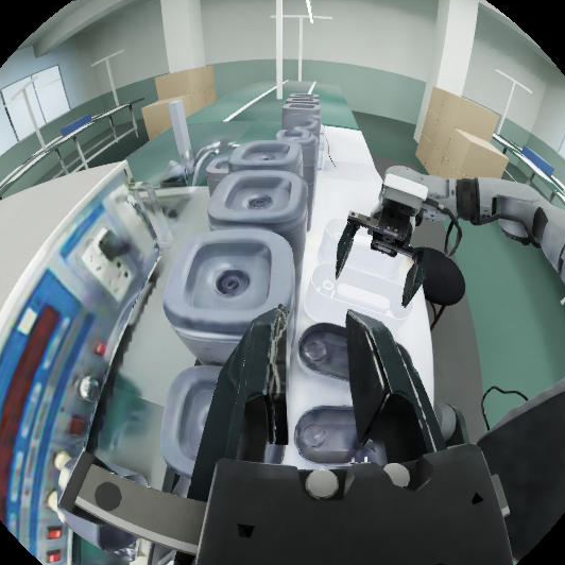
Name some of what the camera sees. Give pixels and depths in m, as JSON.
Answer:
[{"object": "housing", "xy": [295, 115], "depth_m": 0.413}]

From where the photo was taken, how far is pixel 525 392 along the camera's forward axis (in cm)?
90.6

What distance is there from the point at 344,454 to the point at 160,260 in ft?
1.265

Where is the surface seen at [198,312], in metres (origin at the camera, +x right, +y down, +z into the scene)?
(-0.045, 0.016, 0.126)

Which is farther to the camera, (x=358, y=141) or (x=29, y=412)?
(x=358, y=141)

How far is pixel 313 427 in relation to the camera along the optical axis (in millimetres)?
296

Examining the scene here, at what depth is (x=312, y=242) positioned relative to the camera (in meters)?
0.528

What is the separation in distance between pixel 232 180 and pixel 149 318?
20.2 cm

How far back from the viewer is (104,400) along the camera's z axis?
0.692ft

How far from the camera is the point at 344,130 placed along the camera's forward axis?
107.7 centimetres

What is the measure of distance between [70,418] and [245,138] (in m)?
1.121

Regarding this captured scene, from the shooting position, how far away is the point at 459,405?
93.6cm

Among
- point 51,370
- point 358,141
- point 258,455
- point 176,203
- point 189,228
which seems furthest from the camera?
point 358,141

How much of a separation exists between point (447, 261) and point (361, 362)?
1.104 m

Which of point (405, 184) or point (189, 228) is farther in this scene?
point (189, 228)

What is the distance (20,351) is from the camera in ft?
0.350

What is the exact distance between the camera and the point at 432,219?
12.62 inches

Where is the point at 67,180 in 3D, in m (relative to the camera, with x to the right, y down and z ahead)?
(-0.265, -0.132, 0.206)
